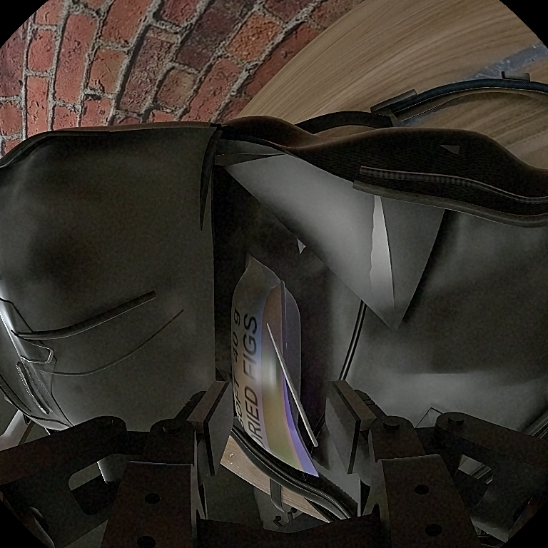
- Say the depth of the point at (484, 365).
- 76 mm
- Tell me how far into the scene the point at (472, 247) sits, measured from the camera.
- 91 mm
- Camera-wise, the point at (516, 246) or the point at (212, 327), which is closer?
- The point at (516, 246)
- In this image, which is closer: the point at (148, 295) or the point at (260, 367)?
- The point at (148, 295)
- Quick one: depth of the point at (449, 136)?
- 81 mm
- How far is the point at (449, 136) to the point at (516, 246)?
- 61 mm
- Any idea how far the point at (212, 327) is from the point at (260, 367)?
- 47 mm
